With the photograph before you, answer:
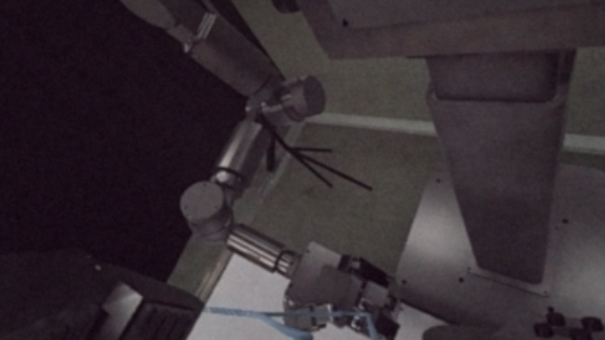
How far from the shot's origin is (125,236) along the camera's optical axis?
1.726m

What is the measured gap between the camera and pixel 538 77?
0.315 meters

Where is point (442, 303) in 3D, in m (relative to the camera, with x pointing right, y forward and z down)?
(0.352, 0.857, 0.335)

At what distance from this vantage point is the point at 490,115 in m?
0.373

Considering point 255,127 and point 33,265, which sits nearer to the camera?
point 33,265

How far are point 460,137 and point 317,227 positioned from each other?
1262 mm

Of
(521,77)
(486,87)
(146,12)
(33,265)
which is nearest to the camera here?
(33,265)

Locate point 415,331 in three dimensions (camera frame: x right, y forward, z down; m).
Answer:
(0.217, 0.655, 0.308)

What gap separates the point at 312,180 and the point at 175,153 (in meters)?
0.773

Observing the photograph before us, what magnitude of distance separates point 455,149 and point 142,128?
5.329ft

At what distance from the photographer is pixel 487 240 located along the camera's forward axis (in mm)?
676

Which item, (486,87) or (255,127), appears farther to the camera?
(255,127)

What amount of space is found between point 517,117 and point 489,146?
0.069 meters

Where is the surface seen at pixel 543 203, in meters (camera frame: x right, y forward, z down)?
(0.345, 0.480, 0.047)

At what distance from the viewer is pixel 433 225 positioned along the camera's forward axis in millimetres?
970

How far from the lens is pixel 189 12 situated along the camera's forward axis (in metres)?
0.473

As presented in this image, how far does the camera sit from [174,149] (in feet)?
6.180

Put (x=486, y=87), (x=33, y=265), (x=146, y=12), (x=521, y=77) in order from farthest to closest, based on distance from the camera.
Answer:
(x=146, y=12) → (x=486, y=87) → (x=521, y=77) → (x=33, y=265)

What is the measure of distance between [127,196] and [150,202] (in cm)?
13.5

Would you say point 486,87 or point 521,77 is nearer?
point 521,77

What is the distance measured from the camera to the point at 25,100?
1342mm

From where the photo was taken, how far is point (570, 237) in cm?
79.9

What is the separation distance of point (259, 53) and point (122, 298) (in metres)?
0.526
